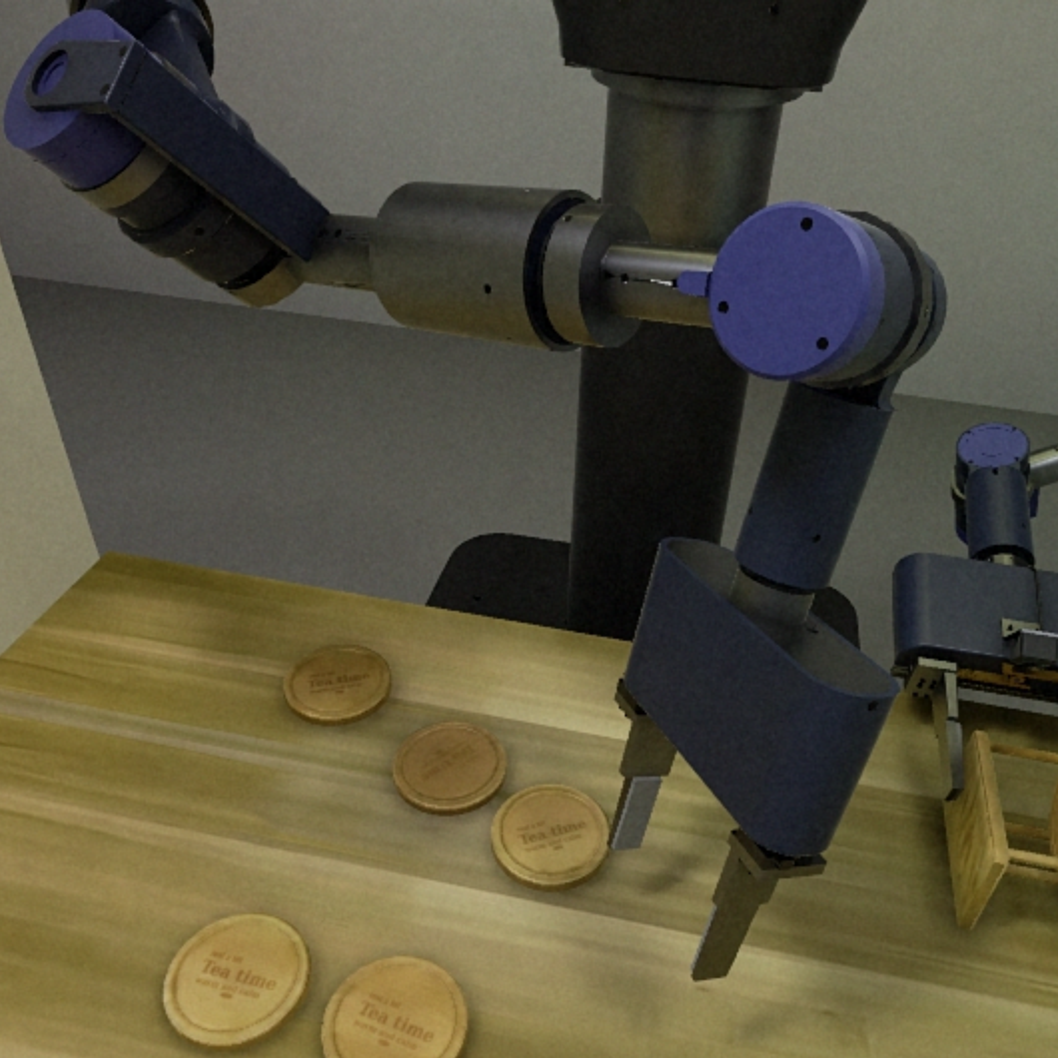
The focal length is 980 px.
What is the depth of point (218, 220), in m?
0.492
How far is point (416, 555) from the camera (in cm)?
203.7
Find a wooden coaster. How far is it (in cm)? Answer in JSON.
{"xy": [380, 1049], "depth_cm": 50.7}
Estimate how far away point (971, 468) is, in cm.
80.4
